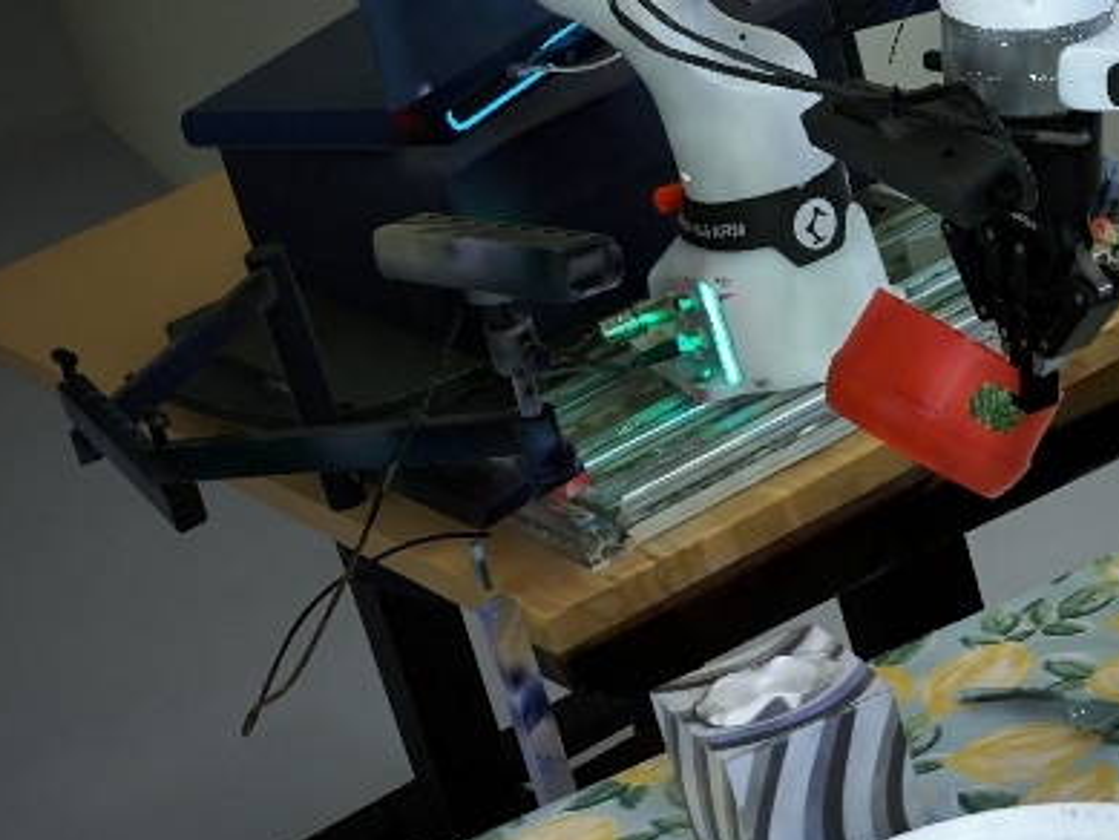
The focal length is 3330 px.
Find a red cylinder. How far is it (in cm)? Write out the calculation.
Pixel: (904, 378)
Endpoints: (844, 342), (1034, 451)
Size in pixels = √((1034 - 844)² + (451 - 342)²) = 219 px
True size ≈ 11.8 cm
Depth = focal length · true size / size in pixels = 3330 · 11.8 / 219 = 179.4 cm
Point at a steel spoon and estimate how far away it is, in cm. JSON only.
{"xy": [1091, 720], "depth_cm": 204.8}
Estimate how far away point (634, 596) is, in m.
2.26
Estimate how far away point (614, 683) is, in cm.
228.4
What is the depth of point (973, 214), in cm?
160.1
